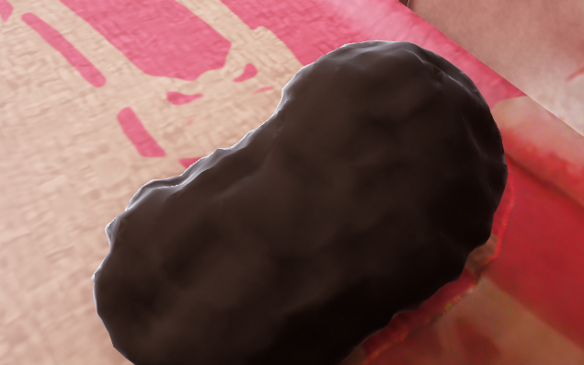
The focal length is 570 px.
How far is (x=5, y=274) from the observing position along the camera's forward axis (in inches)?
13.23

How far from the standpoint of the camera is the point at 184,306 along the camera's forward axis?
26.9 cm

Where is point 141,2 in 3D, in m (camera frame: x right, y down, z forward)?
(-0.139, -0.166, 0.522)

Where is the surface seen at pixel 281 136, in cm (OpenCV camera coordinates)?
(-0.6, -2.6, 32.5)

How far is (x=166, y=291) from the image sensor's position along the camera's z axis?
275 mm

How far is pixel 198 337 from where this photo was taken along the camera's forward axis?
0.861 ft

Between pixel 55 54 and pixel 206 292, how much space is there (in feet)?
0.967

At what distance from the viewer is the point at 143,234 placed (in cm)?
29.2

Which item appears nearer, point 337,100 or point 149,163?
point 337,100

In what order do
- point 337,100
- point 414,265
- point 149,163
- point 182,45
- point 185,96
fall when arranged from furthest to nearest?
point 182,45 > point 185,96 > point 149,163 > point 337,100 > point 414,265

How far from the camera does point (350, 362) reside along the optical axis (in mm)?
316

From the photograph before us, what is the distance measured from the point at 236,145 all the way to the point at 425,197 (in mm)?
118

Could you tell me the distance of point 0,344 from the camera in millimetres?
309

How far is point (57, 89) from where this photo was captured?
1.444 feet

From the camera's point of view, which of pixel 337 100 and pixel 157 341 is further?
pixel 337 100

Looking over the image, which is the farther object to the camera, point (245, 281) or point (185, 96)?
point (185, 96)

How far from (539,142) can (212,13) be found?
301 millimetres

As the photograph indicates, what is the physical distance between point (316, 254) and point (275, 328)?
4.1cm

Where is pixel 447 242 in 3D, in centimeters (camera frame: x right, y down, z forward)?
(8.4, 3.2, 30.6)

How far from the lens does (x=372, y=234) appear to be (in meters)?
0.290

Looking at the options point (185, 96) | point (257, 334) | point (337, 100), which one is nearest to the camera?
point (257, 334)

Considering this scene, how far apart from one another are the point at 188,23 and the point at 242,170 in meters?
0.241

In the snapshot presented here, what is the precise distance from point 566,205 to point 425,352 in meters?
0.163
